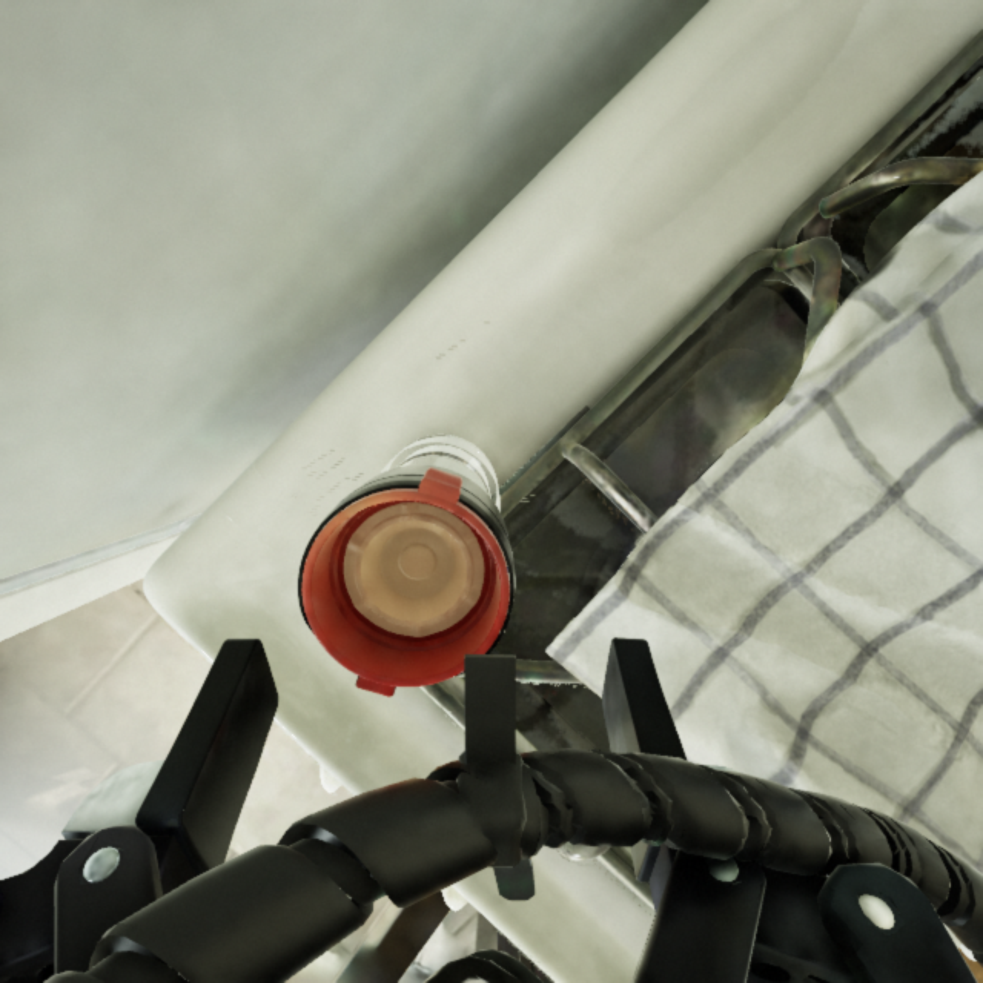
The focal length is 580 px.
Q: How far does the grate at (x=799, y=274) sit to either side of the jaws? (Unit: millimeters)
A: It comes to 123 mm right.
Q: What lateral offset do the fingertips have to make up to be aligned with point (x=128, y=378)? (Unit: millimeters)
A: Probably 94 mm left.
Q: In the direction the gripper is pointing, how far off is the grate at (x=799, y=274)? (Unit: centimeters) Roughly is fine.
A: Still 13 cm.
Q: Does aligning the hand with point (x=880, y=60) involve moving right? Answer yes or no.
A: Yes.
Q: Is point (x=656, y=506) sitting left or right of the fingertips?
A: Point (x=656, y=506)? right.
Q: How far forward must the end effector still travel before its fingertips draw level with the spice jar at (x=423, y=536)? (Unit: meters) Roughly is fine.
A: About 0.01 m along the axis.
